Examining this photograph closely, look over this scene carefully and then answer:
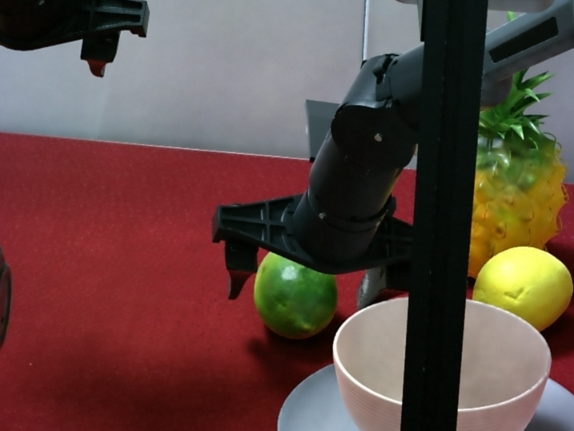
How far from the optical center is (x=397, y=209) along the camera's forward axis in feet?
6.65

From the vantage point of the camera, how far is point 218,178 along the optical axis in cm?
206.7

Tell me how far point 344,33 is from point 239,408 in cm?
43.7

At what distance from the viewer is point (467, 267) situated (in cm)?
128.7

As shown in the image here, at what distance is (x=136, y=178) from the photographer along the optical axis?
2.06 m

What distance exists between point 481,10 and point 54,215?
2.752ft

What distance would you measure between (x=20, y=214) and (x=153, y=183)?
0.12 m

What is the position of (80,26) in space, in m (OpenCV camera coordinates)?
(-0.140, -0.128, 1.673)

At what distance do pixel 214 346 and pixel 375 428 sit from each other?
22.9 cm

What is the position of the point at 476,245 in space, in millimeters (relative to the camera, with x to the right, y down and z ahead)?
(145, 23, 1890)

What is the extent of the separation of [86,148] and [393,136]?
0.55 meters

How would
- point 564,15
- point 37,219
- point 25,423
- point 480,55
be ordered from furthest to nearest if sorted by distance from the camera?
1. point 37,219
2. point 25,423
3. point 564,15
4. point 480,55

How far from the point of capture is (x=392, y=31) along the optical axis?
81.41 inches

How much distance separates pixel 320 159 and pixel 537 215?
25.5cm

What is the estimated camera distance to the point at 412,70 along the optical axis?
1.59m

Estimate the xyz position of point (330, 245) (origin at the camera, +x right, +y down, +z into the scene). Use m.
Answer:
(0.030, 0.021, 1.729)

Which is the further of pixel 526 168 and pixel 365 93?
pixel 526 168

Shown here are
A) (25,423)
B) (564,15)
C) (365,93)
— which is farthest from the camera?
(25,423)

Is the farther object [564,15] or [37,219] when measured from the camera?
[37,219]

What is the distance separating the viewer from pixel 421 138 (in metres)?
1.25

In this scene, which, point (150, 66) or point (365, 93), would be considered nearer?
point (365, 93)

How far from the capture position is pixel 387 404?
1.61 meters

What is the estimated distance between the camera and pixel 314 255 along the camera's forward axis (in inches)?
68.64
